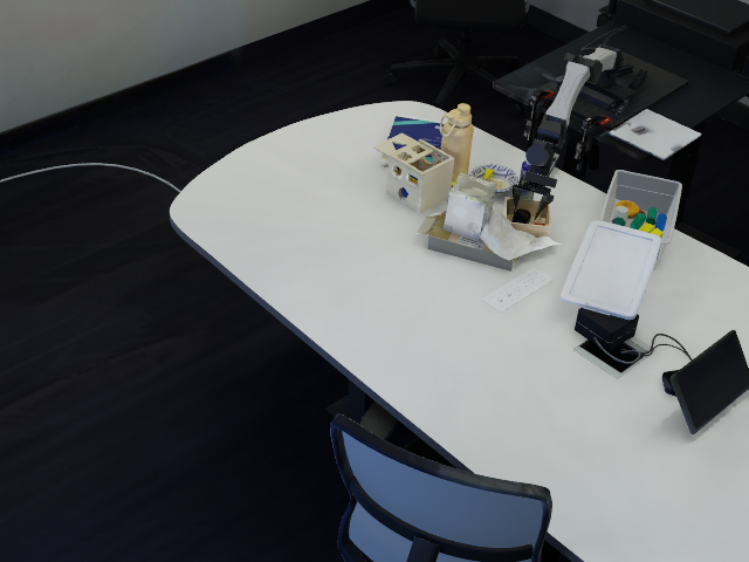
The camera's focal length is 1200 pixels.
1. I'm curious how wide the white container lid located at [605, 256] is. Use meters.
Around 0.21 m.
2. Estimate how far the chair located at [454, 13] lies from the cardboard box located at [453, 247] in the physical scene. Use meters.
Around 2.11 m.
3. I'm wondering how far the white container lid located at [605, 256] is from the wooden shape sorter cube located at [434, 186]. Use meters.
Around 0.57 m.
